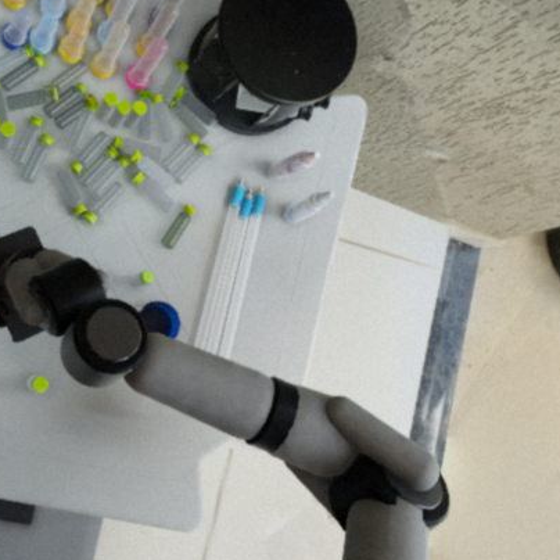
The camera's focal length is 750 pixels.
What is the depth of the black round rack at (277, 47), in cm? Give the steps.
True span ≈ 17.0 cm
Edge pixels: (221, 0), (320, 99)
Span in the image = √((320 - 221)² + (99 - 0)²) = 140 px
Depth = focal length × true span / span in the image = 750 × 17.0 / 140 = 91.1 cm
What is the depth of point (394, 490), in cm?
62.4
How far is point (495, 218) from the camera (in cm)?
183.9
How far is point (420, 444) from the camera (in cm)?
187.0
